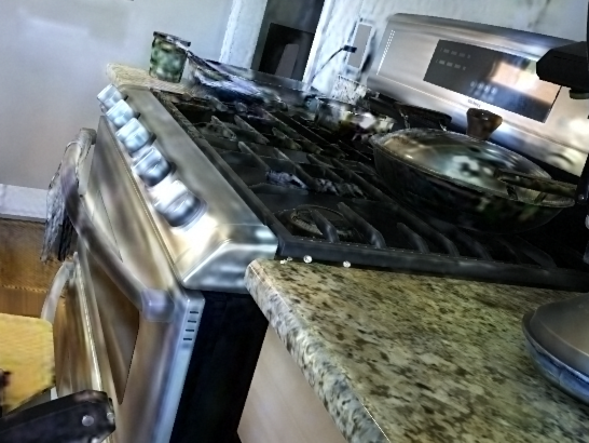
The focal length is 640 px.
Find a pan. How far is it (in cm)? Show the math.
Location: (418, 188)
Edge pixels: (379, 174), (556, 214)
Apparent size = sqrt((556 - 379)^2 + (214 - 174)^2) = 181 px
Real size ≈ 21.7 cm
Distance = focal length * real size / apparent size = 640 * 21.7 / 181 = 76.7 cm
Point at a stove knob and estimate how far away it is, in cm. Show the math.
Location: (179, 210)
Edge pixels: (164, 191), (190, 218)
Apparent size = sqrt((190 - 164)^2 + (218 - 191)^2) = 37 px
Real size ≈ 4.0 cm
Distance = focal length * real size / apparent size = 640 * 4.0 / 37 = 69.2 cm
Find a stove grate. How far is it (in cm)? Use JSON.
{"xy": [288, 241], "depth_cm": 62.7}
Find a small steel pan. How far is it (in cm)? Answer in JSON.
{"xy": [355, 117], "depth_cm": 119.2}
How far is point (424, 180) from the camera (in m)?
0.769
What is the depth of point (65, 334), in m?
1.337
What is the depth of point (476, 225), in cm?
78.3
